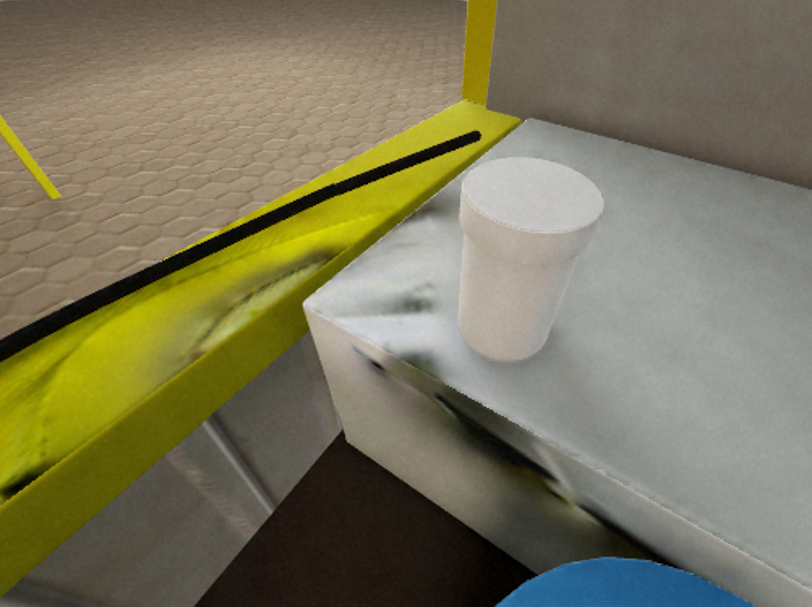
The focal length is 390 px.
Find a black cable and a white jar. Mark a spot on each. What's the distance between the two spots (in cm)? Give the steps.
Black cable: at (303, 203), depth ≈ 22.8 cm
White jar: at (509, 301), depth ≈ 13.9 cm
Gap across the image ≈ 12.0 cm
Depth gap = 22.8 - 13.9 = 8.9 cm
Straight-line distance = sqrt(gap across the image^2 + depth gap^2) = sqrt(12.0^2 + 8.9^2) = 14.9 cm
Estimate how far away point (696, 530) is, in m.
0.126
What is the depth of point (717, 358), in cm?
17.3
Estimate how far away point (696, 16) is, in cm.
27.5
